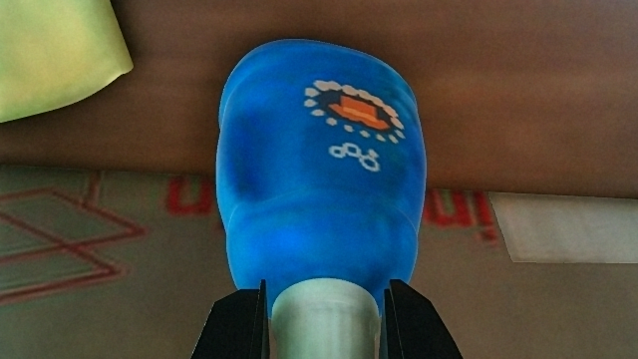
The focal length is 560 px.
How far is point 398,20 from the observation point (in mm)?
213

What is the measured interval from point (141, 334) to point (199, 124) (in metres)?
0.091

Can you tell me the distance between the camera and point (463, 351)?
0.217 meters

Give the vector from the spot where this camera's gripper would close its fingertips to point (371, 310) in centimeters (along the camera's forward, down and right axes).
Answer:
(0.1, -0.4, 1.1)

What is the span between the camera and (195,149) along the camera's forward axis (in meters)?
0.255

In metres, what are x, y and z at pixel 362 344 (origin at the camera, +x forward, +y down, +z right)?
(0.120, 0.036, 0.009)

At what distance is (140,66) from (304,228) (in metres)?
0.131

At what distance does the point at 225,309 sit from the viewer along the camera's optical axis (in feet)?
0.383

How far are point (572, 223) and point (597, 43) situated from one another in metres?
0.088

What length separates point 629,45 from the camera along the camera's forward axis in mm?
221

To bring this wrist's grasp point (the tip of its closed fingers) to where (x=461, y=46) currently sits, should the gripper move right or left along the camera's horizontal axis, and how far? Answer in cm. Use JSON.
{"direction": "right", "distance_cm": 5.5}

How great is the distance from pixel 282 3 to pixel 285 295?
0.122 metres

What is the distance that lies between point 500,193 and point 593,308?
0.219 ft

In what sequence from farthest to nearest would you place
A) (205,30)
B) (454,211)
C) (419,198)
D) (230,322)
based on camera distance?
(454,211) → (205,30) → (419,198) → (230,322)

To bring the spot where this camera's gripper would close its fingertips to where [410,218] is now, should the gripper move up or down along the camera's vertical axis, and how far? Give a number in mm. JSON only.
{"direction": "up", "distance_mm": 23}

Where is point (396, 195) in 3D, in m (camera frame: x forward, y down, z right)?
(0.146, 0.004, 0.020)

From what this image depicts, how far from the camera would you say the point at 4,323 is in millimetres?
209

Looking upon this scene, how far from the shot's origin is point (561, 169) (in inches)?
10.42

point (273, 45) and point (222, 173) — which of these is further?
point (273, 45)

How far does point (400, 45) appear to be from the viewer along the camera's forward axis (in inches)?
8.66

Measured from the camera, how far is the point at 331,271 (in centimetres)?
12.9

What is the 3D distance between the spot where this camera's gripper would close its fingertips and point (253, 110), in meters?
0.073

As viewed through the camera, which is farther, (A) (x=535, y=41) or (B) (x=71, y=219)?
(B) (x=71, y=219)

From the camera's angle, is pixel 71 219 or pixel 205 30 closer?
pixel 205 30

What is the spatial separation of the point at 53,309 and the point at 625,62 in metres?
0.248

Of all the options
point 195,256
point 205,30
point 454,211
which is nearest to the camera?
point 205,30

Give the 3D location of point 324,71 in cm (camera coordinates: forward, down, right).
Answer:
(17.7, -3.4, 0.2)
